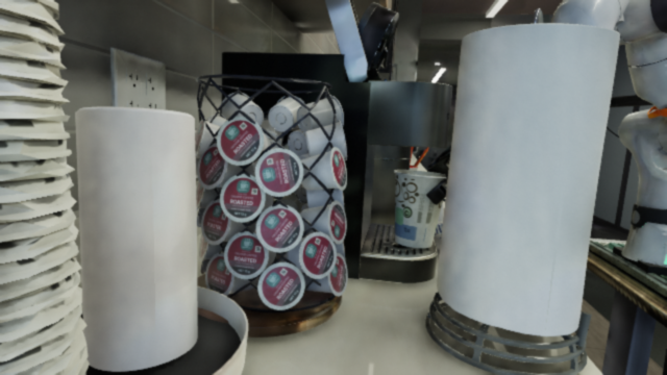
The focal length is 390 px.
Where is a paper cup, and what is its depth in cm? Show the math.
Location: (417, 225)
Endpoints: (395, 208), (440, 208)
Size in pixels = 440 - 395 = 45 px
Physical size ~ 7.0 cm
Distance = focal length * physical size / size in pixels = 390 * 7.0 / 45 = 60.7 cm
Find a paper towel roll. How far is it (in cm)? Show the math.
Location: (529, 272)
Endpoints: (502, 327), (543, 23)
Size in pixels = sqrt((543 - 502)**2 + (327 - 23)**2) = 307 px
Physical size ~ 28.0 cm
Distance = focal length * physical size / size in pixels = 390 * 28.0 / 307 = 35.6 cm
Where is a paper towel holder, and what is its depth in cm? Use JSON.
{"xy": [576, 340], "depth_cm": 38.4}
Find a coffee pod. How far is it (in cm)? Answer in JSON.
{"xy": [336, 210], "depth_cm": 45.8}
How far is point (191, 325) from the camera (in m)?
0.354
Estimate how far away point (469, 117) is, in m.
0.391
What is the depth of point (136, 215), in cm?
30.9
